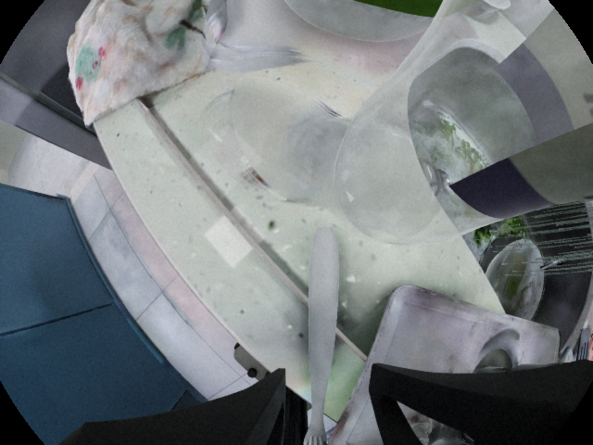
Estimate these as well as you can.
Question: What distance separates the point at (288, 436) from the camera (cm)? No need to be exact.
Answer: 43 cm

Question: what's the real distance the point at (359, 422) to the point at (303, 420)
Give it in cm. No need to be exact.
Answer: 67 cm

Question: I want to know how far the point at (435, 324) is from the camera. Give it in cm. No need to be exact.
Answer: 13 cm

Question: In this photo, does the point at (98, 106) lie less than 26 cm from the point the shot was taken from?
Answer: Yes

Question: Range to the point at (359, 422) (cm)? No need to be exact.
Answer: 10 cm

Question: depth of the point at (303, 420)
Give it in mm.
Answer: 544 mm

